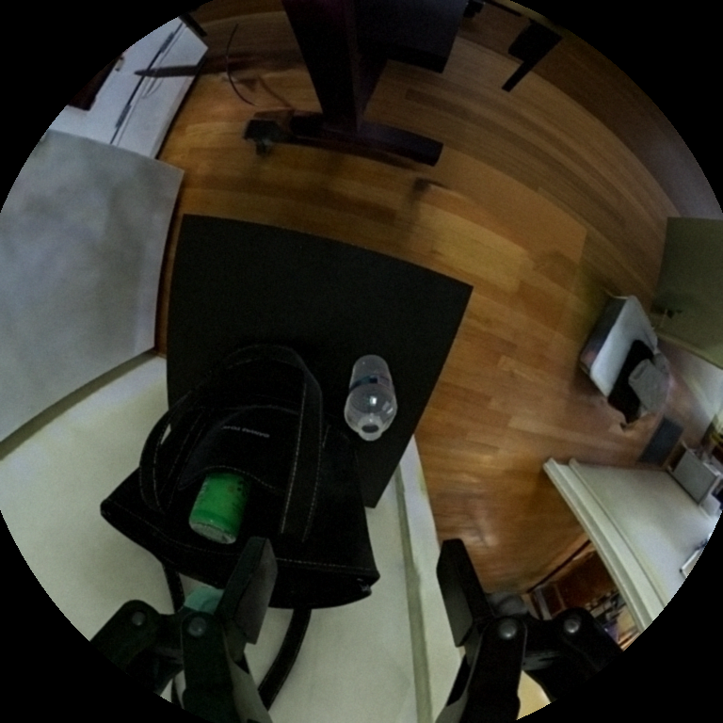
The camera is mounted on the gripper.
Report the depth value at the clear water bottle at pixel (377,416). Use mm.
301

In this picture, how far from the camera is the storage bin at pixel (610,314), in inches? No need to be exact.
31

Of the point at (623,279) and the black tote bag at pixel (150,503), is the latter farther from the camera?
No.

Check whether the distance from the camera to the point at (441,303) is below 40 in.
Yes.

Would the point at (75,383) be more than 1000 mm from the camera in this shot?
No.

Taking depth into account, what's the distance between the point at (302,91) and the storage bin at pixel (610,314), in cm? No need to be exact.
150

